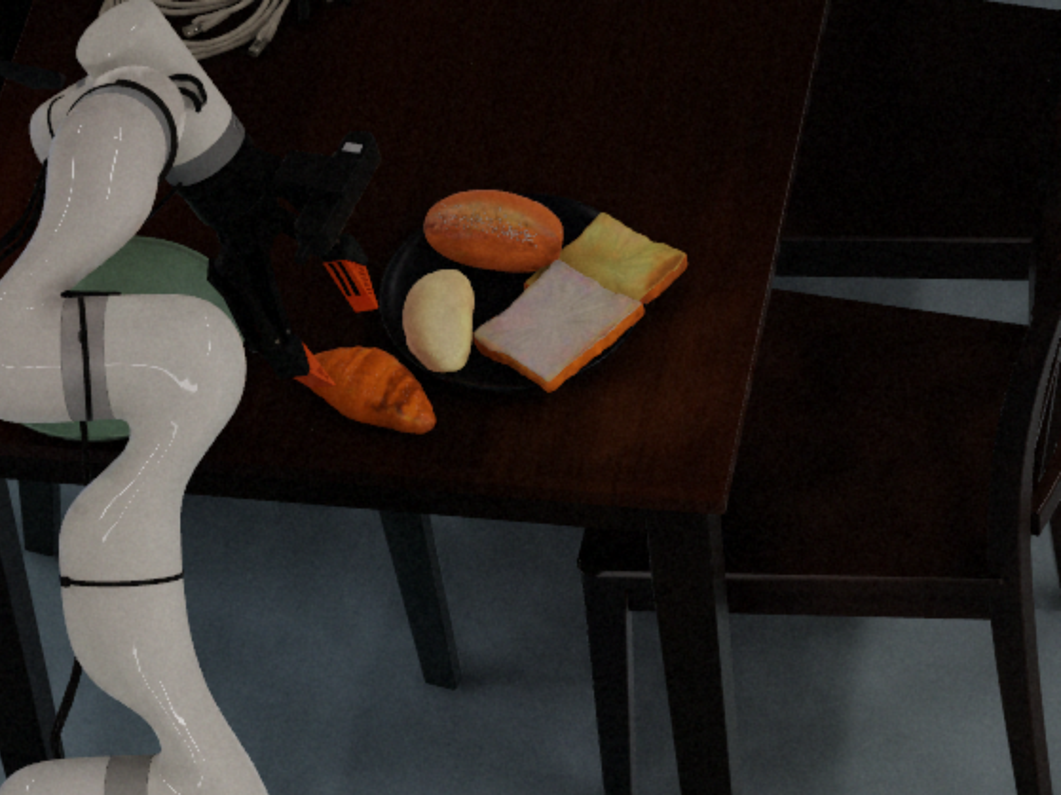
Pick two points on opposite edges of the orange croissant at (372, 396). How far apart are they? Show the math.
Actual span ≈ 6.8 cm
Edge pixels: (366, 422), (383, 351)
Apparent span = √((383 - 366)² + (422 - 351)²) = 73 px
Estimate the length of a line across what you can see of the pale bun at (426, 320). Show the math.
Actual span ≈ 6.4 cm
Edge pixels: (402, 320), (472, 320)
Apparent span = 472 - 402 = 70 px
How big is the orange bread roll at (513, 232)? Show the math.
Actual span ≈ 13.7 cm
Edge pixels: (425, 218), (561, 241)
Apparent span = √((561 - 425)² + (241 - 218)²) = 138 px
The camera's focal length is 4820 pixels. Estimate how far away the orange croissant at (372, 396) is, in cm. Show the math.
Depth = focal length × actual span / apparent span = 4820 × 6.8 / 73 = 449.0 cm
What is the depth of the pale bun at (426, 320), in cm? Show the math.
Depth = focal length × actual span / apparent span = 4820 × 6.4 / 70 = 440.7 cm
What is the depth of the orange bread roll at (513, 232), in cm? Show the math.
Depth = focal length × actual span / apparent span = 4820 × 13.7 / 138 = 478.5 cm
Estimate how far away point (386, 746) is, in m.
5.193
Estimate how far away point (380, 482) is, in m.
4.442
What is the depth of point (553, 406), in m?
4.464
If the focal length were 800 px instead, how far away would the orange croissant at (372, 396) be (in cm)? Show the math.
Depth = focal length × actual span / apparent span = 800 × 6.8 / 73 = 74.5 cm
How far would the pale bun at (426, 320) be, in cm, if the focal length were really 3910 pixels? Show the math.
Depth = focal length × actual span / apparent span = 3910 × 6.4 / 70 = 357.5 cm
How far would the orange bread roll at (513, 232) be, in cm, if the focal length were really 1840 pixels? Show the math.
Depth = focal length × actual span / apparent span = 1840 × 13.7 / 138 = 182.7 cm
